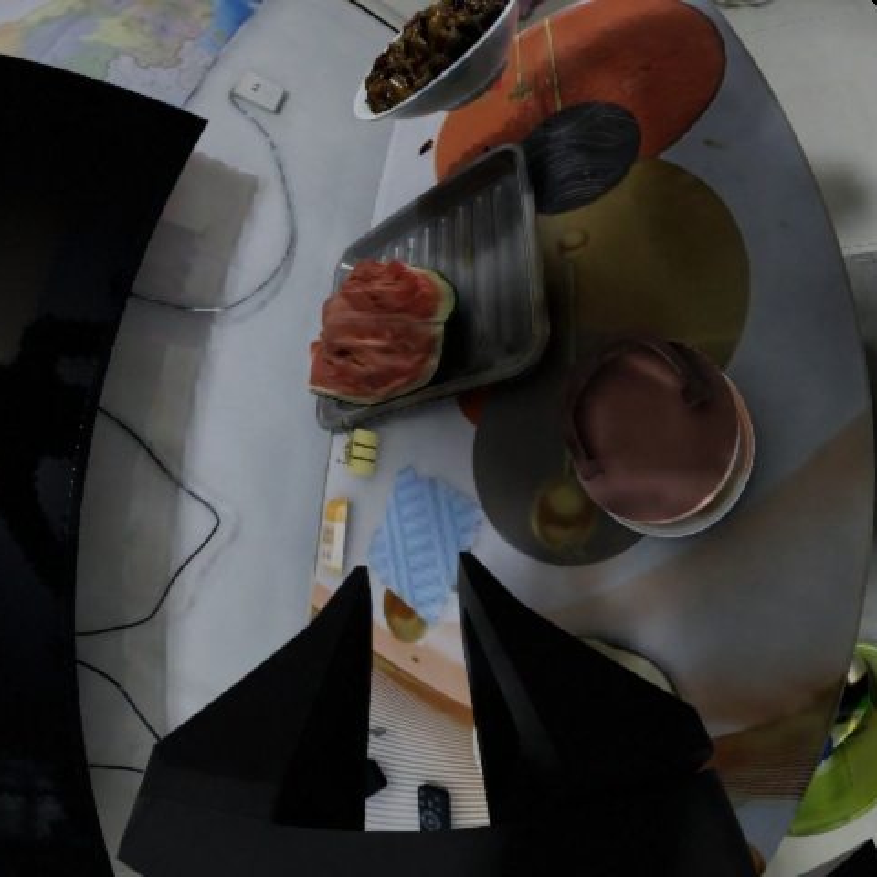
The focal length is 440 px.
(1) Tool tip moves 0.1 m along its heading. Still short of the yellow binder clip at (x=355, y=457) afterwards? (Y/N)
Solution: Y
(2) From fingertips to the small packet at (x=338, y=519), what's the distance? (in m) Roughly is fine.
Solution: approx. 0.43 m
(3) What's the hand-relative offset to the spot at (x=786, y=322)? (in m) Roughly is fine.
Solution: 0.26 m right, 0.06 m up and 0.13 m forward
(4) How far is the blue cloth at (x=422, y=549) from me, looking through this camera? (in m) Roughly is fine.
Solution: approx. 0.43 m
(5) How far are the pincers' tips from the spot at (x=419, y=375)? (in m) Roughly is fine.
Solution: approx. 0.34 m
(6) Estimate the camera's range to the spot at (x=441, y=519). (in m) Roughly is fine.
Solution: approx. 0.41 m
